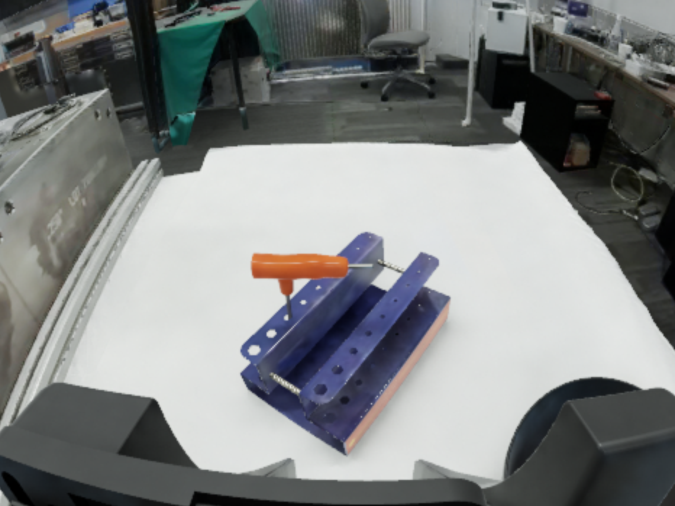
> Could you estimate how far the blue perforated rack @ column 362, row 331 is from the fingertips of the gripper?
198 mm
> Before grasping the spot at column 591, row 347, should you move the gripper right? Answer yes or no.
Yes
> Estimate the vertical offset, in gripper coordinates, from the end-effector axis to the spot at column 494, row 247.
56 mm down
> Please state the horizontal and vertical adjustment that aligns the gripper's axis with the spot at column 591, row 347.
250 mm right and 105 mm down
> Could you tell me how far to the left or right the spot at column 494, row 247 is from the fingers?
183 mm right
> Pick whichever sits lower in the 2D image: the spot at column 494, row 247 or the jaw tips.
The jaw tips
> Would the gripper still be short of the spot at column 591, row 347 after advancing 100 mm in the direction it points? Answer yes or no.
Yes
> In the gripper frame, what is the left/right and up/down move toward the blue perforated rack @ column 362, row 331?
6 mm right and 54 mm down
